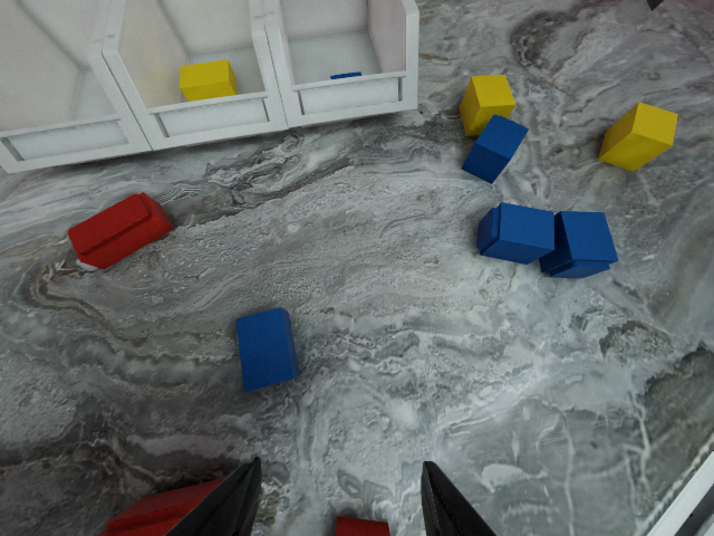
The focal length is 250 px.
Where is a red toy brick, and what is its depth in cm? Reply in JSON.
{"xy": [127, 221], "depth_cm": 20.1}
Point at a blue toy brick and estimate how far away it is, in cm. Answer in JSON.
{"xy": [267, 347], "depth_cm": 16.8}
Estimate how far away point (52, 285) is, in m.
0.211
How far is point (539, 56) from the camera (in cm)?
29.0
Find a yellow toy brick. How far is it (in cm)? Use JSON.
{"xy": [475, 111], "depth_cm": 23.2}
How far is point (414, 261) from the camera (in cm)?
21.3
